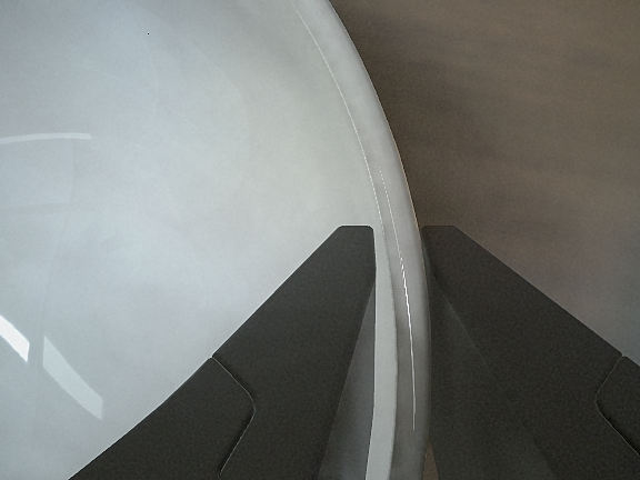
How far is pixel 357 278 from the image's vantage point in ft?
0.240

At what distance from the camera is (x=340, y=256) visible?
7.9 centimetres

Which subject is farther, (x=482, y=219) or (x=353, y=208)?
(x=482, y=219)

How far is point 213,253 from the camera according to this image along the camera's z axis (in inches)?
5.69

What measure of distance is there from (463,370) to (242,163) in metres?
0.079

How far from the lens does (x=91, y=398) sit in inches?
6.02

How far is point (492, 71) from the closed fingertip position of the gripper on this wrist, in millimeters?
66

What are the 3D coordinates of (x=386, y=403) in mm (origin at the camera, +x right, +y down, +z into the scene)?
(9, 21, 100)

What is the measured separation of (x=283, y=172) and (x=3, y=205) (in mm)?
63

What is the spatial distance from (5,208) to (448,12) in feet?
0.312

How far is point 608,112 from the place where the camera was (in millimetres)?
136

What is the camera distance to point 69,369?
0.509 ft

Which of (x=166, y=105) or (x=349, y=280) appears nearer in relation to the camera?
(x=349, y=280)

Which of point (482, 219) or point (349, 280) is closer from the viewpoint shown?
point (349, 280)

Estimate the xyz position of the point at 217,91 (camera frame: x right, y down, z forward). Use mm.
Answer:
(-17, -25, 131)

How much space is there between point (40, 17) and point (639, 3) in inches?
4.14

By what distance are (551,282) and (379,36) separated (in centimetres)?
5.8

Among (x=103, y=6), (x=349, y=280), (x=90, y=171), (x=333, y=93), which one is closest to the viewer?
(x=349, y=280)

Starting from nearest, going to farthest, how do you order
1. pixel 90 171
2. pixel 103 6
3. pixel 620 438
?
pixel 620 438, pixel 103 6, pixel 90 171

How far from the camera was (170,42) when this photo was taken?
0.424ft

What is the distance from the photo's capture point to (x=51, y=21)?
13.5 centimetres

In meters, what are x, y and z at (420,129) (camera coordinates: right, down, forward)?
(0.019, -0.021, 0.147)

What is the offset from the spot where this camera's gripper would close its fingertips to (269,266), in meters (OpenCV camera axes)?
(-0.017, 0.001, 0.044)

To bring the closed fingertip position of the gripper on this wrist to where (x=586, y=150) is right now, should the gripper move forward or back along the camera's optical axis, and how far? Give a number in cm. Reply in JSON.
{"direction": "forward", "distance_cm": 4.4}

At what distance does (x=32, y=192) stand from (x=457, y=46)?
0.088 metres

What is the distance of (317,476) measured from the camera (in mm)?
46

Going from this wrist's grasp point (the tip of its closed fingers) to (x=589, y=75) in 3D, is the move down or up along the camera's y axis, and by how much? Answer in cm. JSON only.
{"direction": "up", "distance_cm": 3.3}
